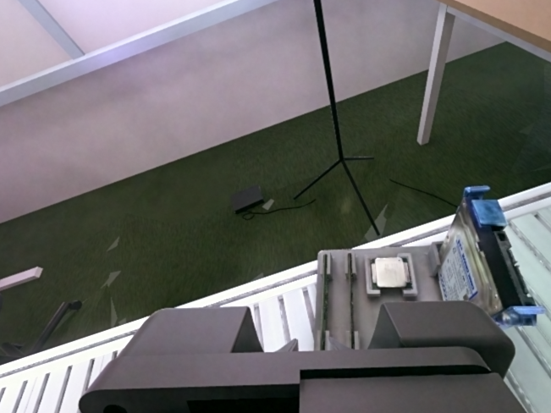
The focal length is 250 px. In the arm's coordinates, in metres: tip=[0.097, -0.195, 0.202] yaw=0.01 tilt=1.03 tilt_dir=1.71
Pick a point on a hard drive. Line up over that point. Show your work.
Hard drive: pixel (493, 289)
Going straight down, the gripper lands at: (345, 365)
Gap right in the image ≈ 0.131 m
Gap up in the image ≈ 0.037 m
Image right, in the arm's axes = (cos(yaw), sin(yaw)) = (cos(0.01), sin(0.01)) = (1.000, 0.010)
Image up, in the arm's axes = (-sin(yaw), cos(yaw)) = (-0.010, 1.000)
Move = gap right · image right + gap up · image up = 0.131 · (1.000, 0.010) + 0.037 · (-0.010, 1.000) = (0.131, 0.038) m
Goal = tip + move = (0.097, -0.195) + (0.131, 0.038) = (0.228, -0.157) m
Length of the move = √(0.131² + 0.038²) = 0.136 m
Lined up before the move (within 0.02 m)? 0.136 ≥ 0.02, so no
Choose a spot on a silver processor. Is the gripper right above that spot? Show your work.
Silver processor: pixel (381, 271)
Going straight down, the gripper lands at: (345, 365)
Gap right in the image ≈ 0.063 m
Gap up in the image ≈ 0.111 m
Image right, in the arm's axes = (cos(yaw), sin(yaw)) = (cos(0.01), sin(0.01)) = (1.000, 0.010)
Image up, in the arm's axes = (-sin(yaw), cos(yaw)) = (-0.010, 1.000)
Move = gap right · image right + gap up · image up = 0.063 · (1.000, 0.010) + 0.111 · (-0.010, 1.000) = (0.062, 0.112) m
Goal = tip + move = (0.097, -0.195) + (0.062, 0.112) = (0.159, -0.083) m
Length of the move = √(0.062² + 0.112²) = 0.128 m
Lined up (within 0.02 m)? 0.128 ≥ 0.02, so no
